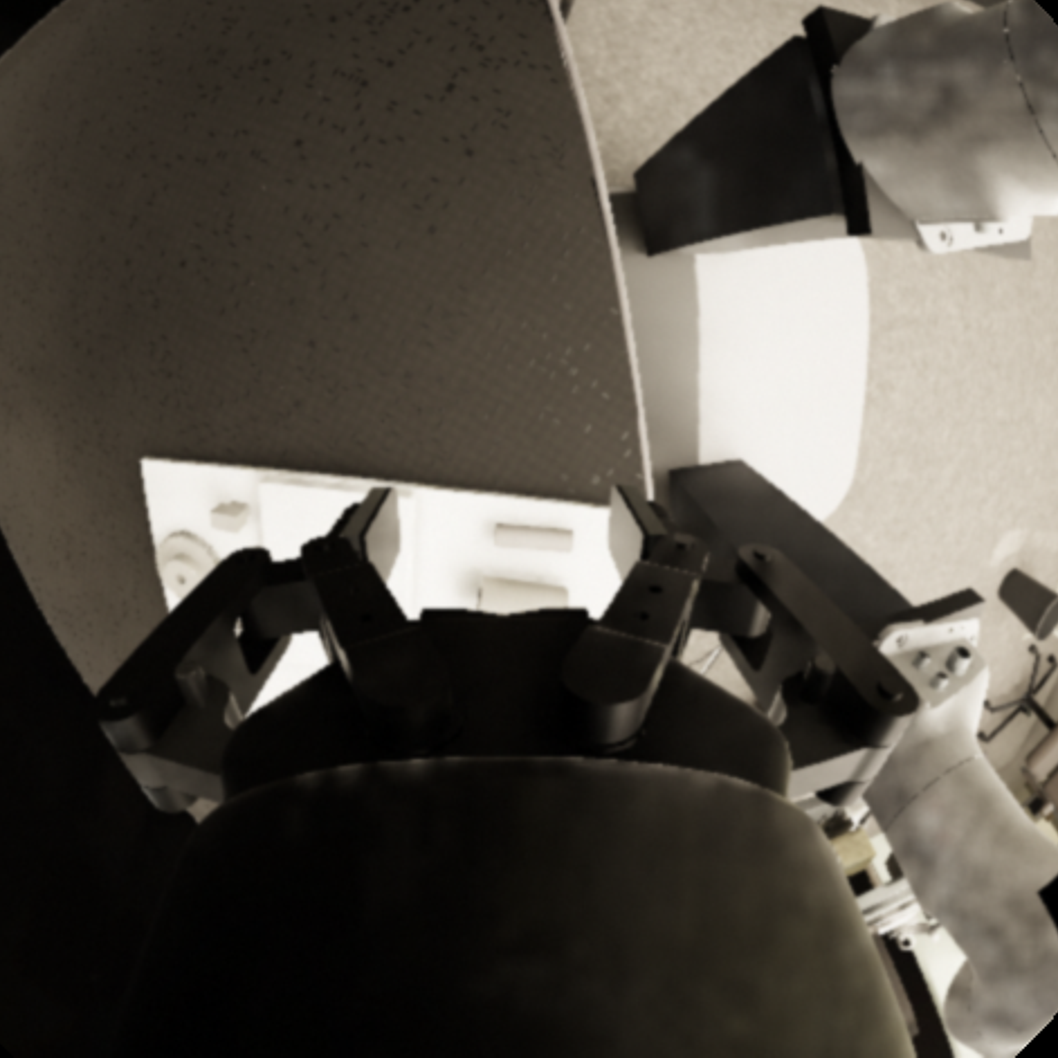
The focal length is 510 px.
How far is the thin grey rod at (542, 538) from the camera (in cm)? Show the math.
True span: about 5.0 cm
Edge pixels: (494, 534), (572, 541)
Span in the image = sqrt((572 - 494)^2 + (541 - 534)^2) = 78 px
Distance from the camera = focal length * true span / span in the image = 510 * 5.0 / 78 = 32.7 cm
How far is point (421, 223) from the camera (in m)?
0.257
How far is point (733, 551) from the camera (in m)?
0.589
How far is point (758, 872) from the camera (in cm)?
2.4
